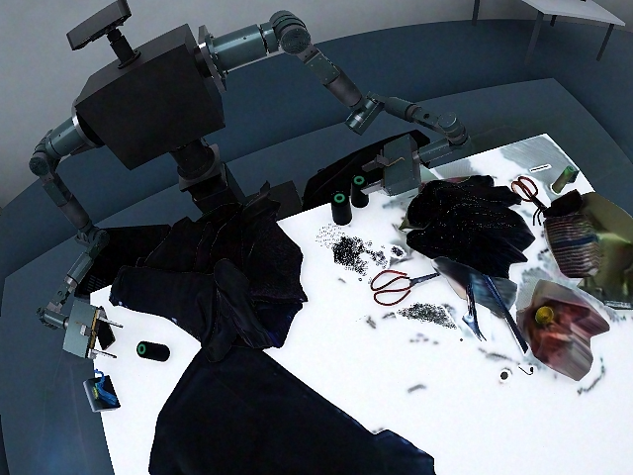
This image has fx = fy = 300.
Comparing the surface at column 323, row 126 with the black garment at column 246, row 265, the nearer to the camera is the black garment at column 246, row 265.
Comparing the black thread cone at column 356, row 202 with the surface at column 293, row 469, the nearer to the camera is the surface at column 293, row 469.
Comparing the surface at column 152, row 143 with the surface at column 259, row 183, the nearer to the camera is the surface at column 152, row 143.
